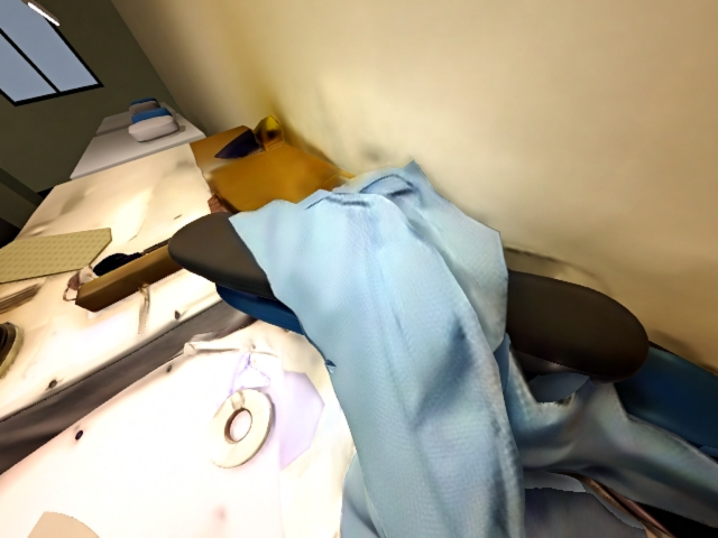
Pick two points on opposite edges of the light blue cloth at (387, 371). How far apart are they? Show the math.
Real size ≈ 13.3 cm
Endpoints: (336, 397), (481, 326)
Apparent size = √((481 - 336)² + (397 - 326)²) = 161 px
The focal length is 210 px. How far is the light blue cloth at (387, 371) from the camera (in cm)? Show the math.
Depth = focal length · real size / apparent size = 210 · 13.3 / 161 = 17.3 cm
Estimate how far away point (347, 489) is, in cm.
22.4
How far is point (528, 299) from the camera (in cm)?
22.1
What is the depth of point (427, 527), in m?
0.121
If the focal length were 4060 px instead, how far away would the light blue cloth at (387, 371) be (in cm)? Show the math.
Depth = focal length · real size / apparent size = 4060 · 13.3 / 161 = 335.4 cm
